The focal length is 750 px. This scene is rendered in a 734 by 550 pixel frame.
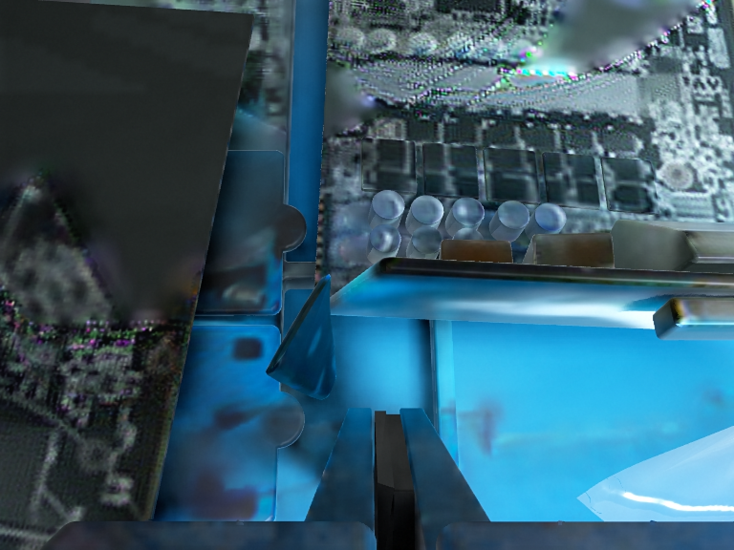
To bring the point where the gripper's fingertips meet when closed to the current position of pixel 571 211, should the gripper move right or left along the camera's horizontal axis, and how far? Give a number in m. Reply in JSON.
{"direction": "right", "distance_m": 0.041}

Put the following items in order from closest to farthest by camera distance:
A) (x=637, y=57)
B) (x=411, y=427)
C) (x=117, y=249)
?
(x=411, y=427), (x=117, y=249), (x=637, y=57)

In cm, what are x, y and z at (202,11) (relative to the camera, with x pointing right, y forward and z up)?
(-3.6, 16.3, 5.7)

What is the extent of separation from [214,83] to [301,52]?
3.9 centimetres

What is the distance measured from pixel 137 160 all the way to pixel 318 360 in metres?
0.055

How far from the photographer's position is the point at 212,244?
0.515 feet

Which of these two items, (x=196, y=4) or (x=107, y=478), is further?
(x=196, y=4)

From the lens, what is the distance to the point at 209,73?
0.516 ft

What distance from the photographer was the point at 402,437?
0.382 ft

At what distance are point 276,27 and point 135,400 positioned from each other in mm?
99

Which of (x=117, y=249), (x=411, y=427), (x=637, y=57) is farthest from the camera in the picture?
(x=637, y=57)

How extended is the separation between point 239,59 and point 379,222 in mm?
46

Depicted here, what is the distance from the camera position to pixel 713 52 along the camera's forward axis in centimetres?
18.2

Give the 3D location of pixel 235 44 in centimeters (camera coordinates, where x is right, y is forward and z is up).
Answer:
(-2.8, 16.0, 4.9)

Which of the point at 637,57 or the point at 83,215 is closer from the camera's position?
the point at 83,215

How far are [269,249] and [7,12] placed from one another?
7.7 cm

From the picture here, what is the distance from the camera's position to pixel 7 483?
12.9 centimetres

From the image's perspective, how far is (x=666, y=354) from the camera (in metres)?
0.159

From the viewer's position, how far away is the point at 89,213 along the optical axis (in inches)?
5.77

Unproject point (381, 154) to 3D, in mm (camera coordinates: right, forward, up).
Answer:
(3, 163, 26)

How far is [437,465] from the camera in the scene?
10.0cm

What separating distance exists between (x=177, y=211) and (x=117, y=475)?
0.051 m

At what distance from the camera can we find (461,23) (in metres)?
0.179

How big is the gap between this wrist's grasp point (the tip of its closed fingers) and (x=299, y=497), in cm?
2.3

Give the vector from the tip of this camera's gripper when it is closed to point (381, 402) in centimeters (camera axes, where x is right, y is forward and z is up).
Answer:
(0.0, 2.1, 0.9)

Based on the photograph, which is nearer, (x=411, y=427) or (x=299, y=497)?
(x=411, y=427)

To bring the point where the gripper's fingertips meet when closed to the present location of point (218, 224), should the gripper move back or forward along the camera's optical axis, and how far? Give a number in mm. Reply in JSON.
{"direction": "forward", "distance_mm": 25}
